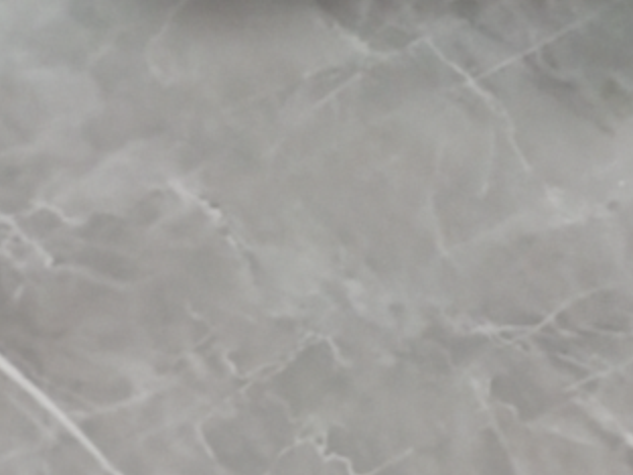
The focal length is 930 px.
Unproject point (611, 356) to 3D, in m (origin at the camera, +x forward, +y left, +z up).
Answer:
(0.222, -0.072, -0.029)

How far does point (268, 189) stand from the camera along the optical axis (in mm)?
250

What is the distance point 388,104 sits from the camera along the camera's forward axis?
243 mm

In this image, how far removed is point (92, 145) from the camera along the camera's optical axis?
0.869 ft

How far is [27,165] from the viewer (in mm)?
269

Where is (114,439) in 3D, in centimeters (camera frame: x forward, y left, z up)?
(25.5, 5.1, -5.2)

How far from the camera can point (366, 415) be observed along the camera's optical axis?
238mm

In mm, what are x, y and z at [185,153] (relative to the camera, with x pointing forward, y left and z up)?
(257, 35, 23)

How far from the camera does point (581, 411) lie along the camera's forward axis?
0.223 m

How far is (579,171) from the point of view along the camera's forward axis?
22.8 cm

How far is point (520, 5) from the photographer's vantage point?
9.28 inches

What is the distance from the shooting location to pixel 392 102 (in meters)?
0.243
